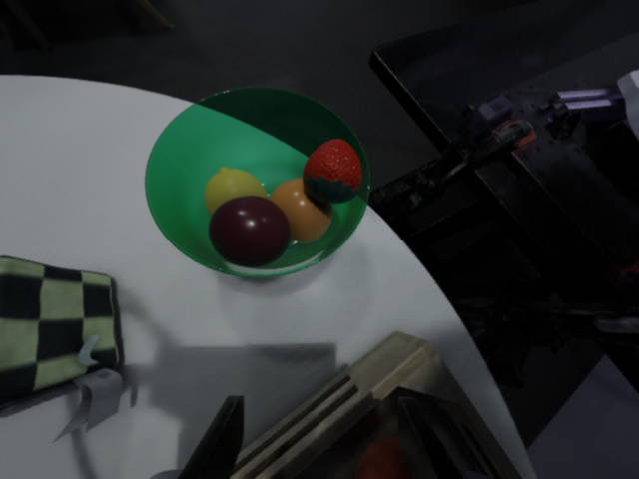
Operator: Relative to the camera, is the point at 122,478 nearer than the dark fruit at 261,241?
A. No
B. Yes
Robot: A
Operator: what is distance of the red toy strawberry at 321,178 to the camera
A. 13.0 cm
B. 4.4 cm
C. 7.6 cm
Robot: A
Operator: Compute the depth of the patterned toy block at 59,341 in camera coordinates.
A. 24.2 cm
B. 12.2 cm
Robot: B
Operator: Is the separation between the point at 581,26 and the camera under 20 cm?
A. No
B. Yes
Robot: A
